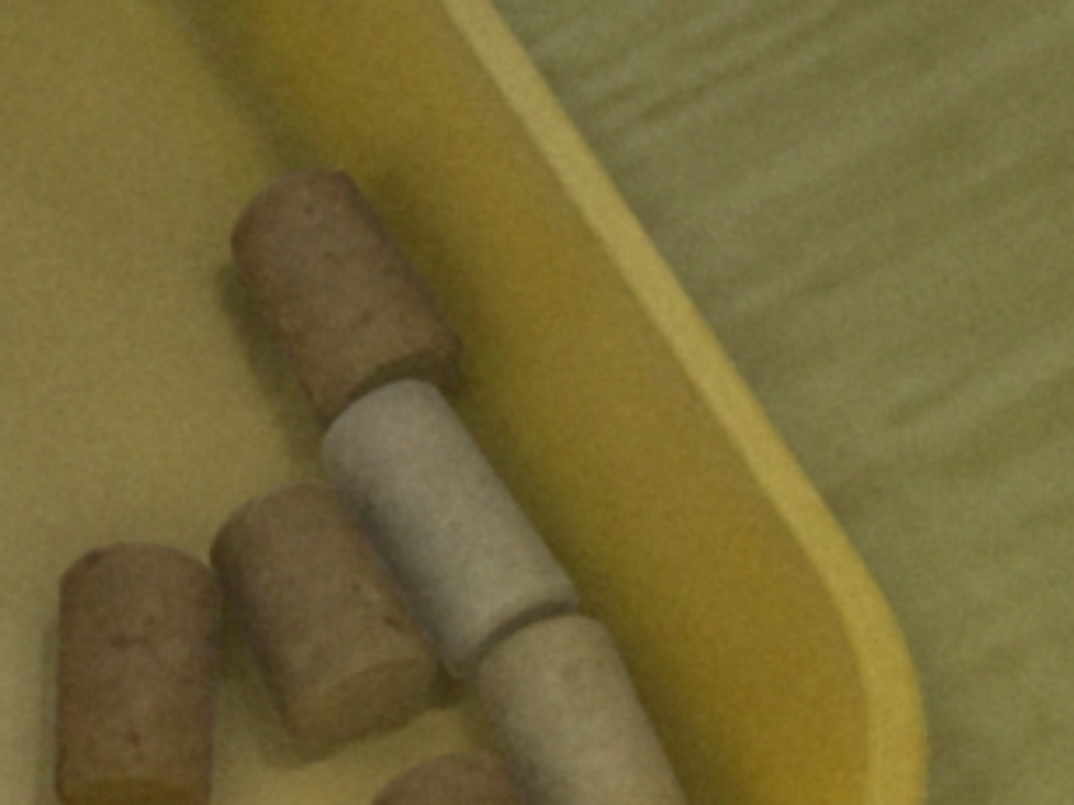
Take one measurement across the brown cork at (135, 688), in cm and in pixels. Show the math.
Physical span ≈ 2.1 cm
Edges: (56, 687), (216, 691)
Span in pixels = √((216 − 56)² + (691 − 687)²) = 160 px
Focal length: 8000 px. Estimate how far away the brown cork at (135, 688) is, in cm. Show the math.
Depth = focal length × physical span / span in pixels = 8000 × 2.1 / 160 = 105.0 cm
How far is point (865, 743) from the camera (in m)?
0.993
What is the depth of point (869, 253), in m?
1.102
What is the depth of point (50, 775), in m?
1.053
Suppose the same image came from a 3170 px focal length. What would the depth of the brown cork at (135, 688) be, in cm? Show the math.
Depth = focal length × physical span / span in pixels = 3170 × 2.1 / 160 = 41.6 cm
